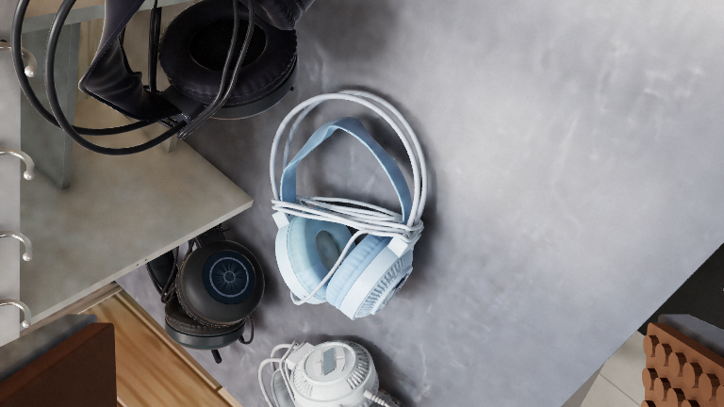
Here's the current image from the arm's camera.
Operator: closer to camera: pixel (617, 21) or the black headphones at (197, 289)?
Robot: Pixel (617, 21).
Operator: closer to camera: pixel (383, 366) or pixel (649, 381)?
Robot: Pixel (649, 381).
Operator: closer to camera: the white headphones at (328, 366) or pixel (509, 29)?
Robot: Pixel (509, 29).
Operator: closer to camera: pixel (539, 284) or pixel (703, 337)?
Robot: Pixel (703, 337).
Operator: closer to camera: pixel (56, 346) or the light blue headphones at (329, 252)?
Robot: Pixel (56, 346).
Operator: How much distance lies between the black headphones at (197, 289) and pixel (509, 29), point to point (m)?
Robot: About 0.476m.
